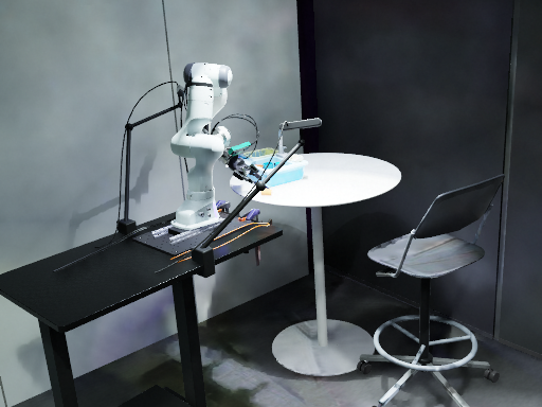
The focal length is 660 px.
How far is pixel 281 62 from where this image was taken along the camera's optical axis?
4.162 meters

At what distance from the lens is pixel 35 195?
330.7 centimetres

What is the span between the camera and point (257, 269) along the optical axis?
4.424 metres

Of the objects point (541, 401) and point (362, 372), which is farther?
point (362, 372)

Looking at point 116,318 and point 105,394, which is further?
point 116,318

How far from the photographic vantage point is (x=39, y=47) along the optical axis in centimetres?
316.1

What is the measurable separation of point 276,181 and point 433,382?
1.339 m

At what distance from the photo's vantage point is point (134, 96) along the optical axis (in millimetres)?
3549

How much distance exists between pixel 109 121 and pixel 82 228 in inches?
23.25

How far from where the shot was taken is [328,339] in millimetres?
3880

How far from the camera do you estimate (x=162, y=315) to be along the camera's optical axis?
3.987 metres

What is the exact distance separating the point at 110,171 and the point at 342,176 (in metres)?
1.249

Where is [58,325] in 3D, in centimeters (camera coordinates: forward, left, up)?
(220.0, 71.2, -41.0)

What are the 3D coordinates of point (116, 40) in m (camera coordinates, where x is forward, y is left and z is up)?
(3.411, 0.801, 0.845)

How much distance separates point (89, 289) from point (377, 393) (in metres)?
1.679

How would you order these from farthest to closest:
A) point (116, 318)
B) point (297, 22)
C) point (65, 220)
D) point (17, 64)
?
point (297, 22) → point (116, 318) → point (65, 220) → point (17, 64)

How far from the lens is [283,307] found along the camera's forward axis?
4.311 meters
